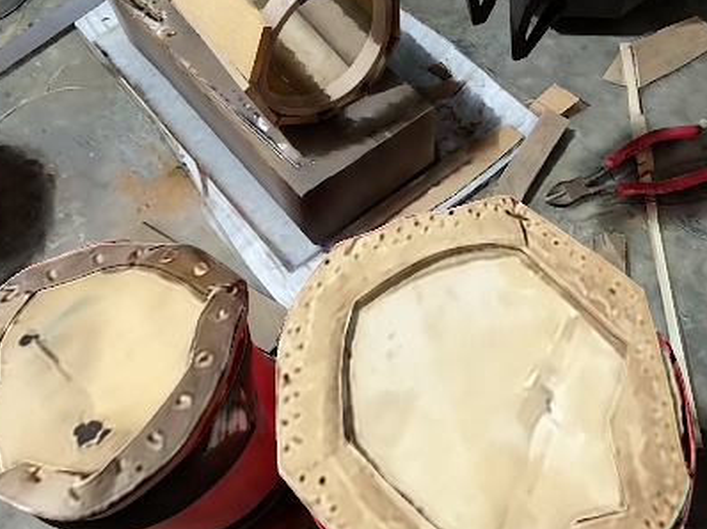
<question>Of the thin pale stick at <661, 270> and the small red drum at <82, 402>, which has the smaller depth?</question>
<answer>The small red drum</answer>
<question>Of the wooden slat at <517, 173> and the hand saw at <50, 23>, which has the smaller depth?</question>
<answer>The wooden slat</answer>
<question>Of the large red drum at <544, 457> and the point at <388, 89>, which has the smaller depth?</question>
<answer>The large red drum at <544, 457></answer>
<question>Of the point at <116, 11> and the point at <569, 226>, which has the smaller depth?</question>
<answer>The point at <569, 226></answer>
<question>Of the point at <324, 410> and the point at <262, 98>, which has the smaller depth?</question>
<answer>The point at <324, 410></answer>
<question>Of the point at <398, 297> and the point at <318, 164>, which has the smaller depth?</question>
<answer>The point at <398, 297></answer>
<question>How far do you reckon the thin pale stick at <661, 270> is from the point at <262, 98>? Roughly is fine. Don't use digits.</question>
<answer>Forty-four centimetres</answer>
